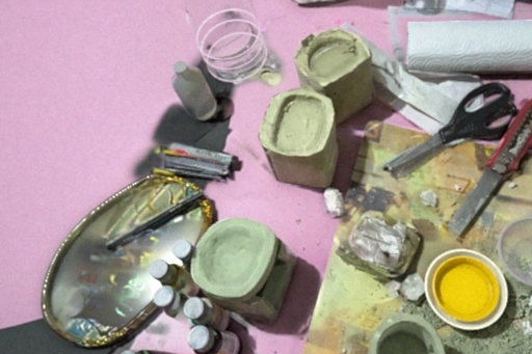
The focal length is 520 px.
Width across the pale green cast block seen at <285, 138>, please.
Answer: 9.4 cm.
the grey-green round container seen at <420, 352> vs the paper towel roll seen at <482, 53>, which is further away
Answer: The paper towel roll.
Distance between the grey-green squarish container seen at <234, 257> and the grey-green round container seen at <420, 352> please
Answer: 21.4 cm.
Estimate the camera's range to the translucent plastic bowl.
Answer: 57.1 cm.
